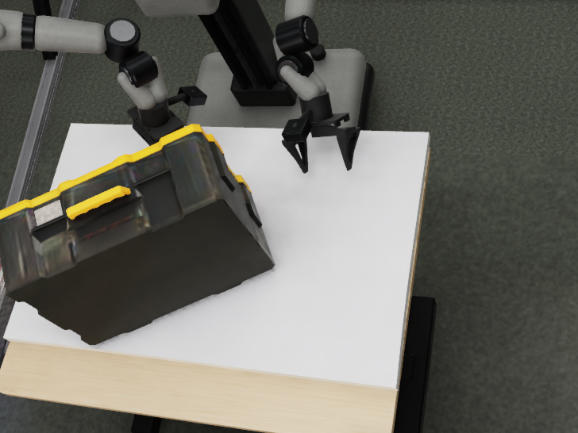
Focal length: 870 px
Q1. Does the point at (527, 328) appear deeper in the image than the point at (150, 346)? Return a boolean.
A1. true

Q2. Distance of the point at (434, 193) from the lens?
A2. ~227 centimetres

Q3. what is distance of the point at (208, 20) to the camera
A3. ~198 centimetres

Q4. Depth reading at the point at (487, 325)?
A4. ~208 centimetres

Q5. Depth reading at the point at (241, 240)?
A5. ~150 centimetres

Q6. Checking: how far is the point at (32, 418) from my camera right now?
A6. ~232 centimetres

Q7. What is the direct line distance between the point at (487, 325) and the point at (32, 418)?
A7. ~122 centimetres

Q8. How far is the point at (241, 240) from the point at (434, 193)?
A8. ~90 centimetres

